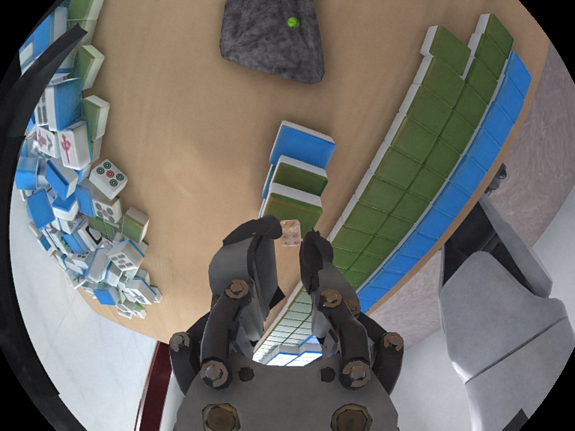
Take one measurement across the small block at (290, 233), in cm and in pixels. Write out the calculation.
Actual size ≈ 1.5 cm
Opposite edges: (290, 219), (290, 246)
Size in pixels = 246 − 219 = 27 px
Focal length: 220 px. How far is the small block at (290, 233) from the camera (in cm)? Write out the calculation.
Depth = focal length × actual size ÷ size in pixels = 220 × 1.5 ÷ 27 = 12.2 cm
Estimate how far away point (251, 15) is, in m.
0.095
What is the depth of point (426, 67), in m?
0.115
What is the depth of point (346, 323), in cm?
6.6
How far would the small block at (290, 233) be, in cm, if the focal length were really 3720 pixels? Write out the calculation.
Depth = focal length × actual size ÷ size in pixels = 3720 × 1.5 ÷ 27 = 206.7 cm
